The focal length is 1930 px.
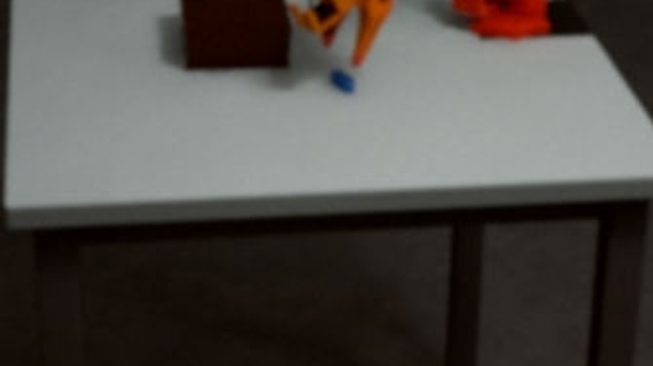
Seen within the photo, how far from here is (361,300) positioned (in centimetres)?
310.4

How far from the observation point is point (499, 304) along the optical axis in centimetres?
310.0

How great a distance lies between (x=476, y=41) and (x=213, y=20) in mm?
305

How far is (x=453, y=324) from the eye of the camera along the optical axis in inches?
108.47

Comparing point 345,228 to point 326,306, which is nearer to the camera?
point 345,228

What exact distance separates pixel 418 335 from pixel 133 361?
1.453ft

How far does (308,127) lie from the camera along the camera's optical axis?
194.3 centimetres

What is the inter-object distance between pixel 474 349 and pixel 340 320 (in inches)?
13.06

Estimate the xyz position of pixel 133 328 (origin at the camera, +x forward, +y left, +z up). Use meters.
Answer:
(3.018, 0.301, -0.226)

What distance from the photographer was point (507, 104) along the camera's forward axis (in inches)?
78.82

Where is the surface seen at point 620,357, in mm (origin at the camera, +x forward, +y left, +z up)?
(1980, -302, -179)

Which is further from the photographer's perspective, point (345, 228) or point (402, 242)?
point (402, 242)

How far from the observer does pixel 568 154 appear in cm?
189.6

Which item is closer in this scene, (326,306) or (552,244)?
(326,306)

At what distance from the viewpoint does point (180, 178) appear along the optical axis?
1.837 meters

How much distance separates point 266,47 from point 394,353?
1.006 metres

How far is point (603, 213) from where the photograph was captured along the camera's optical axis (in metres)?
1.911
